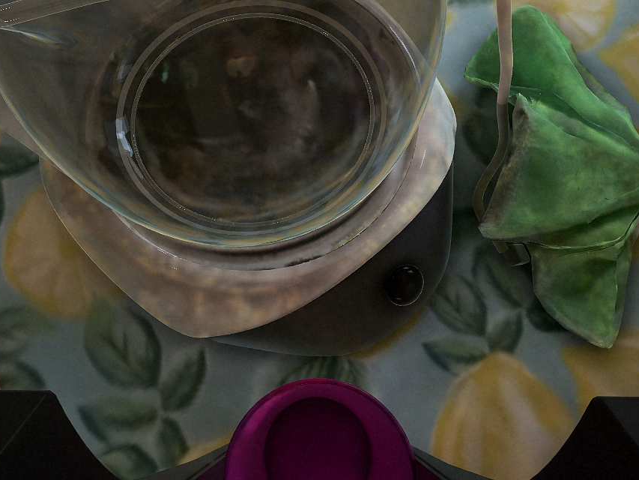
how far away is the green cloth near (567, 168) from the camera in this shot ~198 millimeters
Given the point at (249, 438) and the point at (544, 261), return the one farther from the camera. the point at (544, 261)
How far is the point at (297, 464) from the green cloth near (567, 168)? ~160 millimeters
